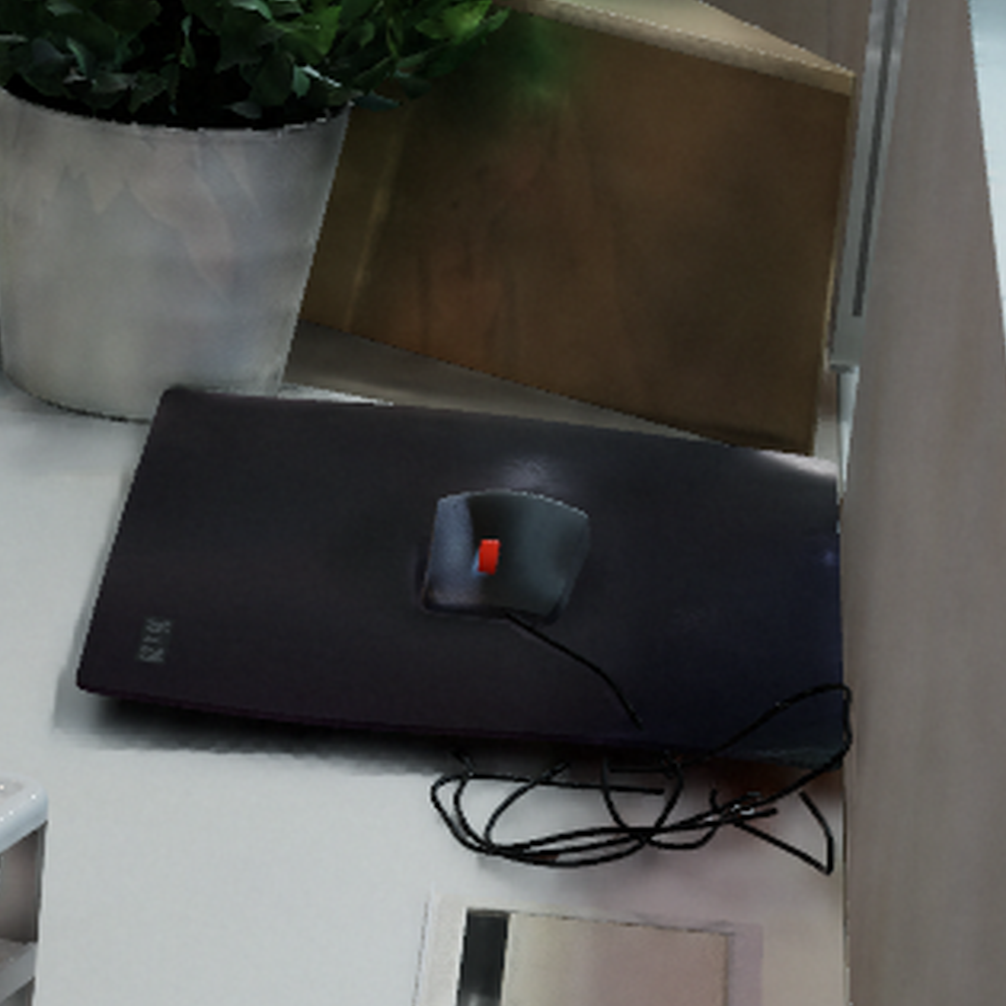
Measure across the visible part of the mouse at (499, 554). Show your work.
Physical size ≈ 6.1 cm
Edge pixels: (431, 546), (584, 564)
Apparent size = √((584 − 431)² + (564 − 546)²) = 154 px
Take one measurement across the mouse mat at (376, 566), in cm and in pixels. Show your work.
Physical size ≈ 28.8 cm
Edge pixels: (111, 544), (839, 605)
Apparent size = √((839 − 111)² + (605 − 544)²) = 731 px
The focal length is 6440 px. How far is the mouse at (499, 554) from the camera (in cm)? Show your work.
Depth = focal length × physical size ÷ apparent size = 6440 × 6.1 ÷ 154 = 255.1 cm
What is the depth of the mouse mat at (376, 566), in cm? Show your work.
Depth = focal length × physical size ÷ apparent size = 6440 × 28.8 ÷ 731 = 253.7 cm
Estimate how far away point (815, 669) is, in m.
2.498
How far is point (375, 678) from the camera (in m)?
2.436
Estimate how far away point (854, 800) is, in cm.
231.7
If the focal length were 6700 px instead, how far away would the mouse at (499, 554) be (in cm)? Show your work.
Depth = focal length × physical size ÷ apparent size = 6700 × 6.1 ÷ 154 = 265.4 cm
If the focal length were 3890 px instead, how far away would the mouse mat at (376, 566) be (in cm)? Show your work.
Depth = focal length × physical size ÷ apparent size = 3890 × 28.8 ÷ 731 = 153.3 cm
